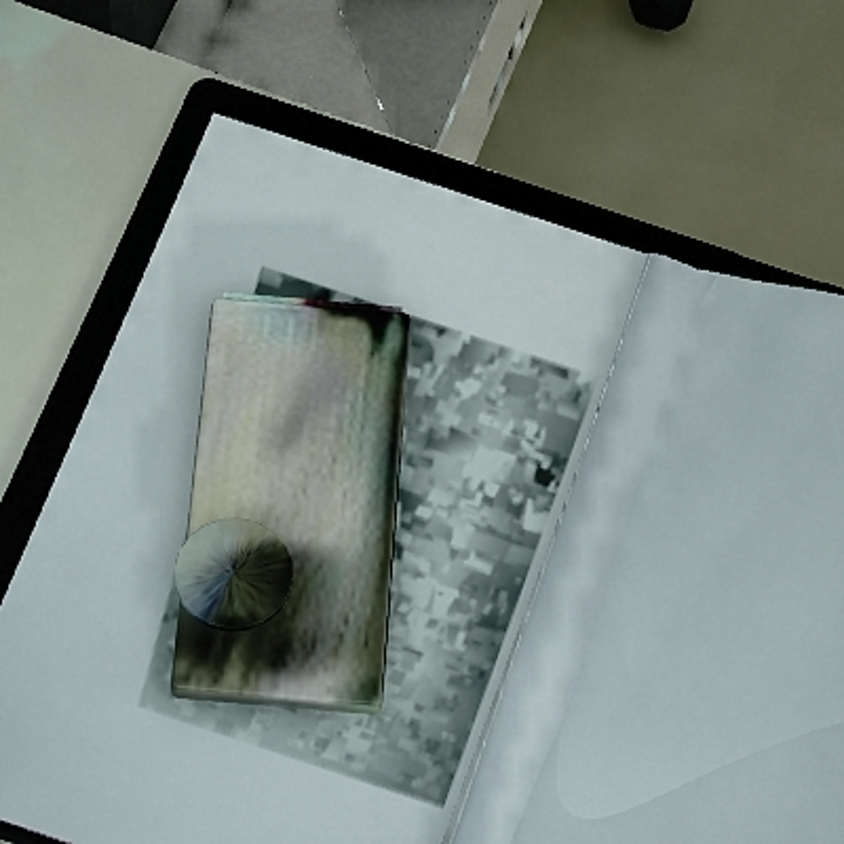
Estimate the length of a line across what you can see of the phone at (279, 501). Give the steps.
True span ≈ 7.7 cm
Edge pixels: (190, 495), (396, 510)
Apparent span = √((396 - 190)² + (510 - 495)²) = 207 px
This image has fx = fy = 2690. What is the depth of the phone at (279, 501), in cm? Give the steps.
Depth = focal length × true span / apparent span = 2690 × 7.7 / 207 = 100.1 cm
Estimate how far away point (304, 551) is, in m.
0.990
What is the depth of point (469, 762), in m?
0.971
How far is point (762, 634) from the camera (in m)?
0.980
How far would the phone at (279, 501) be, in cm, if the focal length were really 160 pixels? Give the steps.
Depth = focal length × true span / apparent span = 160 × 7.7 / 207 = 6.0 cm
